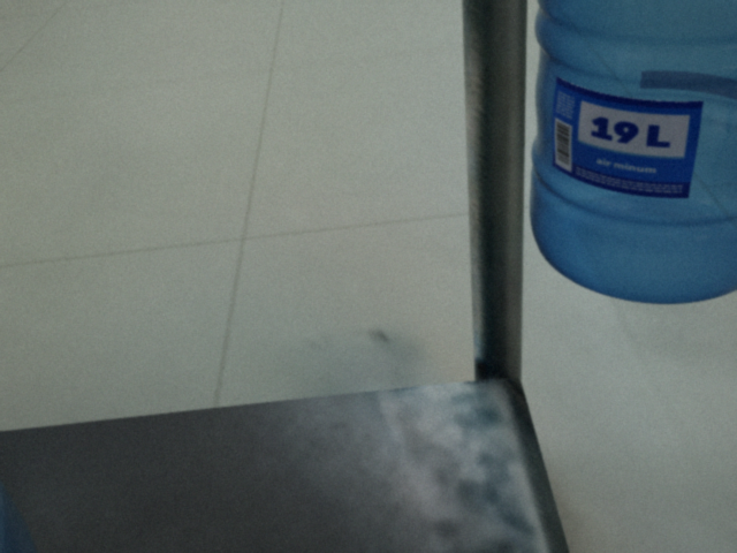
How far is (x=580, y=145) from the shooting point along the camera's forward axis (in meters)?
0.727

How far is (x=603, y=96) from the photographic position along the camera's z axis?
0.685 metres

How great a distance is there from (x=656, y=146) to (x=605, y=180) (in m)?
0.061

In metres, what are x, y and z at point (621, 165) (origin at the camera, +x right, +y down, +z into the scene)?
(0.232, -0.102, 0.708)

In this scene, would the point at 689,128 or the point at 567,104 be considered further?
the point at 567,104

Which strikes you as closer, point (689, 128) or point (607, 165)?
point (689, 128)

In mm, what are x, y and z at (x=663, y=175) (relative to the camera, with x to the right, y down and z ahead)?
(267, -91, 696)

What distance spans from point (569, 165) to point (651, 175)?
0.082 meters

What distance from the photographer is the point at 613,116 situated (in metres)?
0.687

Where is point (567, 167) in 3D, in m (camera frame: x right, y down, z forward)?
(0.196, -0.107, 0.758)

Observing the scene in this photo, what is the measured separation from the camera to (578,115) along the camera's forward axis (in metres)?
0.713

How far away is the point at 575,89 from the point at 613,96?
0.132ft

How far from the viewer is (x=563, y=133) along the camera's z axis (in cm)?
74.0

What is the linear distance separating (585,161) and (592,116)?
0.048 metres

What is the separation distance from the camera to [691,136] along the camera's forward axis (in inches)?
26.29

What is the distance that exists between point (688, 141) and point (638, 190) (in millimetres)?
65

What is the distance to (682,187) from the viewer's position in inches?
27.56

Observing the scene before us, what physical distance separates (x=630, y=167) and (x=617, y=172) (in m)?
0.013

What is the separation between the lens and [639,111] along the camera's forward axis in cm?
67.2

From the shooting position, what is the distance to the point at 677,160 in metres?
0.683

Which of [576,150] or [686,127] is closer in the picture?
[686,127]
